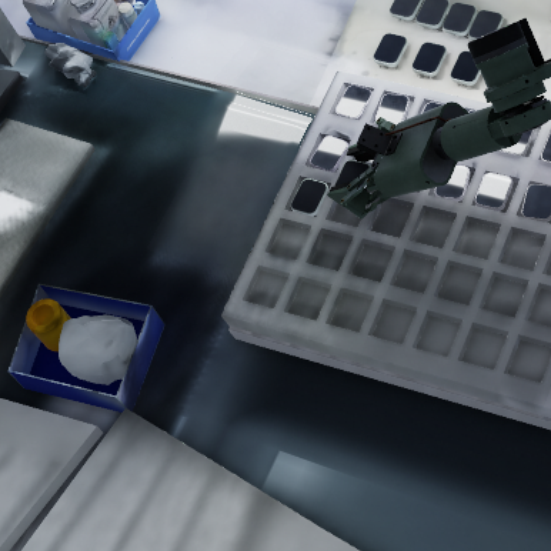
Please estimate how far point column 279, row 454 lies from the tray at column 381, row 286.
~0.8 ft

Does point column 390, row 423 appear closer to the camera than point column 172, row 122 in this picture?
yes

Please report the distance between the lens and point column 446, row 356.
~5.6 ft

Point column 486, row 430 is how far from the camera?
~5.6 ft

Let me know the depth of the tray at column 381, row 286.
~5.8 ft

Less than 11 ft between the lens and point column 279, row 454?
yes

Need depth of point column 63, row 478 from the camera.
~6.0 ft

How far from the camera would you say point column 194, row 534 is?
~5.6 ft

